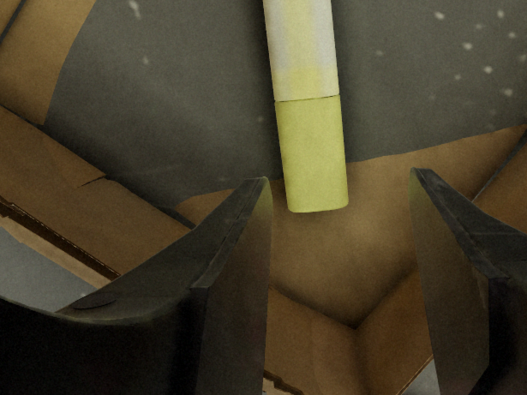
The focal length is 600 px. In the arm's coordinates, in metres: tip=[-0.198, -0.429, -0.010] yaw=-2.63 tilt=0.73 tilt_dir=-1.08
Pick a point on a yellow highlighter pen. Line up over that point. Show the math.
Yellow highlighter pen: pixel (293, 11)
Where the gripper would land: (328, 123)
Gap right in the image ≈ -0.009 m
Gap up in the image ≈ 0.039 m
Image right, in the arm's axes = (cos(yaw), sin(yaw)) = (cos(-2.63), sin(-2.63)) = (-0.872, -0.490)
Image up, in the arm's axes = (-sin(yaw), cos(yaw)) = (0.490, -0.872)
Move = gap right * image right + gap up * image up = -0.009 * (-0.872, -0.490) + 0.039 * (0.490, -0.872) = (0.027, -0.030) m
Target = tip + move = (-0.198, -0.429) + (0.027, -0.030) = (-0.171, -0.459) m
Length of the move = sqrt(0.027^2 + (-0.030)^2) = 0.040 m
Lined up already (within 0.02 m)? 0.040 >= 0.02, so no
